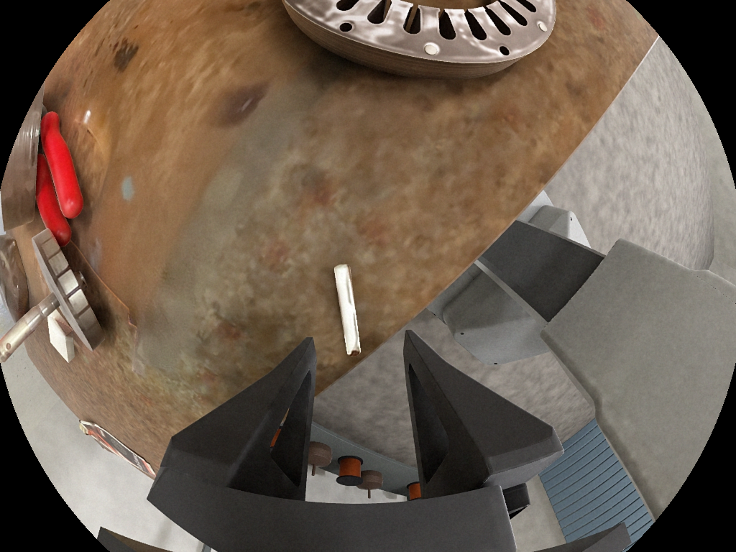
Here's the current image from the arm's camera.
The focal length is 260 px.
<question>Can you tell me which is farther away, the rotor at (x=84, y=318) or the slotted metal ring at (x=435, y=54)?
[A] the rotor [B] the slotted metal ring</question>
<answer>A</answer>
<question>The grease pouch at (x=141, y=464) or the slim white stick at (x=348, y=322): which one is farther away from the camera?
[A] the grease pouch [B] the slim white stick</question>
<answer>A</answer>
<question>Is the surface at (x=613, y=297) more than 13 centimetres from where the picture was taken?
[A] Yes [B] No</question>
<answer>A</answer>
<question>I'd like to know how much farther the surface at (x=391, y=384) is than the surface at (x=454, y=527) from where the camera is.
[A] 68.4 centimetres [B] 23.9 centimetres [C] 40.4 centimetres [D] 115.5 centimetres</question>
<answer>D</answer>
